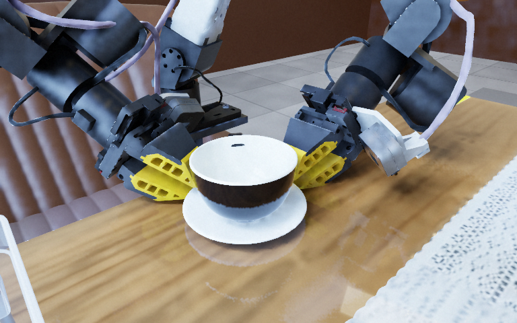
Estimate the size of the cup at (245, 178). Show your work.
Actual size ≈ 9.3 cm
Edge pixels: (190, 169), (291, 186)
Size in the image = √((291 - 190)² + (186 - 169)²) = 102 px
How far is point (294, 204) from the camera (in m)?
0.371
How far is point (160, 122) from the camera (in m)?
0.387
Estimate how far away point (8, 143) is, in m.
0.915
